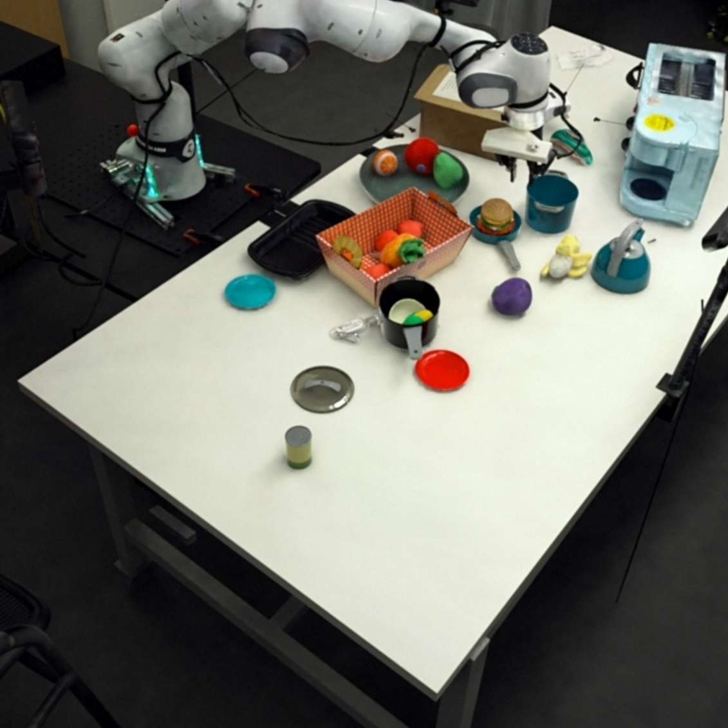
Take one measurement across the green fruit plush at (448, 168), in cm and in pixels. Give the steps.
Real size ≈ 7.4 cm
Edges: (448, 155), (448, 188)
Size in pixels = 188 - 155 = 33 px
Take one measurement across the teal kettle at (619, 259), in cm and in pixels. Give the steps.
Real size ≈ 11.4 cm
Edges: (591, 264), (648, 254)
Size in pixels = sqrt((648 - 591)^2 + (264 - 254)^2) = 58 px
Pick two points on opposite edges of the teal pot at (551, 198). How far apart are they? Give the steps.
Real size ≈ 10.8 cm
Edges: (525, 198), (575, 205)
Size in pixels = sqrt((575 - 525)^2 + (205 - 198)^2) = 50 px
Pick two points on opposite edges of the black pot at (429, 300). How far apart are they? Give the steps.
Real size ≈ 13.4 cm
Edges: (389, 343), (428, 283)
Size in pixels = sqrt((428 - 389)^2 + (343 - 283)^2) = 72 px
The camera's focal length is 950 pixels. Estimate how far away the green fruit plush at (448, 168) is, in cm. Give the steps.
Distance from the camera = focal length * real size / size in pixels = 950 * 7.4 / 33 = 213.0 cm
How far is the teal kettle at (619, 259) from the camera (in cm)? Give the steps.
Distance from the camera = focal length * real size / size in pixels = 950 * 11.4 / 58 = 186.7 cm
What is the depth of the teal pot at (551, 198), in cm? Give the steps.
Distance from the camera = focal length * real size / size in pixels = 950 * 10.8 / 50 = 205.2 cm
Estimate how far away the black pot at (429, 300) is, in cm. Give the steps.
Distance from the camera = focal length * real size / size in pixels = 950 * 13.4 / 72 = 176.8 cm
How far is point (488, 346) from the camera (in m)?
1.803
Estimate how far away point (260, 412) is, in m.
1.655
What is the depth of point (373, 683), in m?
2.103
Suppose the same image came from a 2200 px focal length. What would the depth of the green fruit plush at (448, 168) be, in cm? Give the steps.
Distance from the camera = focal length * real size / size in pixels = 2200 * 7.4 / 33 = 493.3 cm
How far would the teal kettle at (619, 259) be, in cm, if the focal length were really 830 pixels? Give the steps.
Distance from the camera = focal length * real size / size in pixels = 830 * 11.4 / 58 = 163.1 cm
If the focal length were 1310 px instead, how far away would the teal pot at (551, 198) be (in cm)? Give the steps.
Distance from the camera = focal length * real size / size in pixels = 1310 * 10.8 / 50 = 283.0 cm
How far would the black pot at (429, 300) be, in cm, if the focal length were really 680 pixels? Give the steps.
Distance from the camera = focal length * real size / size in pixels = 680 * 13.4 / 72 = 126.6 cm
